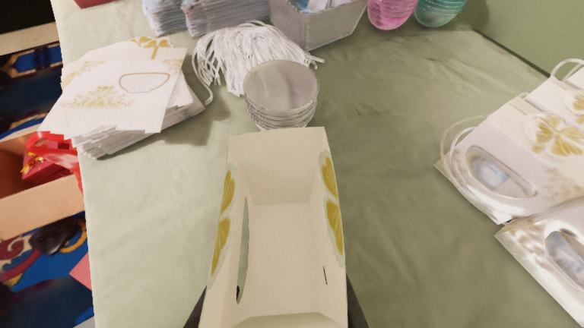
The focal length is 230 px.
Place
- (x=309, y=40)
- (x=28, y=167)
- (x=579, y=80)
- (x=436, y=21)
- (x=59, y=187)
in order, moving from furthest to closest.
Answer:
(x=28, y=167)
(x=59, y=187)
(x=436, y=21)
(x=309, y=40)
(x=579, y=80)

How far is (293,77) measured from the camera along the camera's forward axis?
277mm

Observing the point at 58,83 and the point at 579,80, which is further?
the point at 58,83

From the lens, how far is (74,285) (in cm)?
78.6

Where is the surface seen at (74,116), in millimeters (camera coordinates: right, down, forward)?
(-248, -54, 261)

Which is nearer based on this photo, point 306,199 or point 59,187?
point 306,199

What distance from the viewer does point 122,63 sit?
1.009 ft

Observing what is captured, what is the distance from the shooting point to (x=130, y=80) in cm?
29.1

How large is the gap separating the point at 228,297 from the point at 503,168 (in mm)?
315

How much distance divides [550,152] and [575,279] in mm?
124

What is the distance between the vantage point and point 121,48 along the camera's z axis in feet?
1.05

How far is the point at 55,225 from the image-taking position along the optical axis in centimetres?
85.1

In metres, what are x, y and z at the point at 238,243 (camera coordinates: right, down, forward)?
(-0.031, 0.046, 0.131)

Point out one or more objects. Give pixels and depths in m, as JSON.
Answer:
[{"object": "white gift box", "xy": [258, 165], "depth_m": 0.145}, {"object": "pink bowl", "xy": [401, 15], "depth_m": 0.381}, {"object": "small whitish bowl", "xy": [288, 77], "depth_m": 0.279}]

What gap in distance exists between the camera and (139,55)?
315mm

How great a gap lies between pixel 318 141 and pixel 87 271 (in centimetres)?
102.4

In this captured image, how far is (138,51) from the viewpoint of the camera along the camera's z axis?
12.53 inches

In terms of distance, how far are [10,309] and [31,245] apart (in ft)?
0.65
